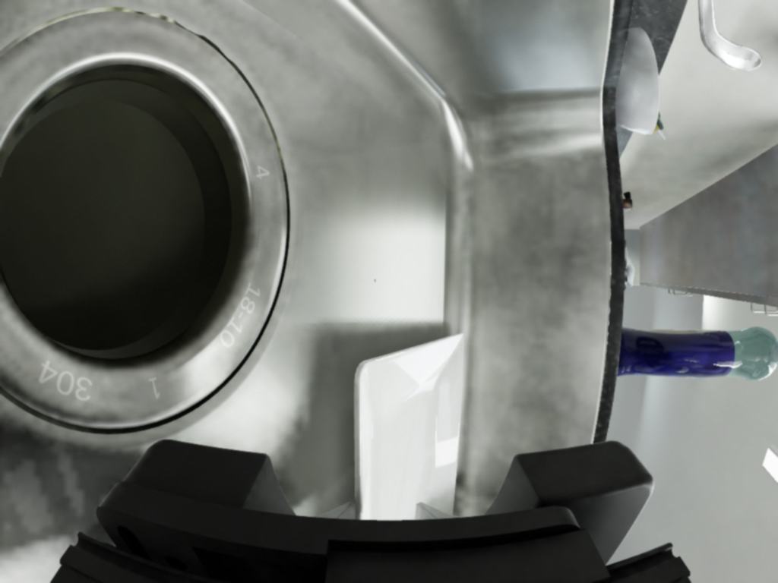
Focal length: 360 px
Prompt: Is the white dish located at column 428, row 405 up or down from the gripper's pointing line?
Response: down

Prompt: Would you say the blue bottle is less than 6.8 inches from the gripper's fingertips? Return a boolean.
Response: False

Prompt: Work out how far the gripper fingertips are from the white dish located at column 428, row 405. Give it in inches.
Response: 4.7

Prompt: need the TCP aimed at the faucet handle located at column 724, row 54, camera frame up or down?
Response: up

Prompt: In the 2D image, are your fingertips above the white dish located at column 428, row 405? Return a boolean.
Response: False

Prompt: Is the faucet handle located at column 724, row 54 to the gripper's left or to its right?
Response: right

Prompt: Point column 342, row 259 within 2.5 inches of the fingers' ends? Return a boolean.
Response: False

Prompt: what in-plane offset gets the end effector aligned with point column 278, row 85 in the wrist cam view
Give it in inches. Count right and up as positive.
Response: [-1.6, 6.7]

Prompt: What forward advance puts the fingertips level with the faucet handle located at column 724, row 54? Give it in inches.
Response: 2.4

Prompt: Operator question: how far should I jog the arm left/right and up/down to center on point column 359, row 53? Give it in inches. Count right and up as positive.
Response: [-0.5, 7.9]

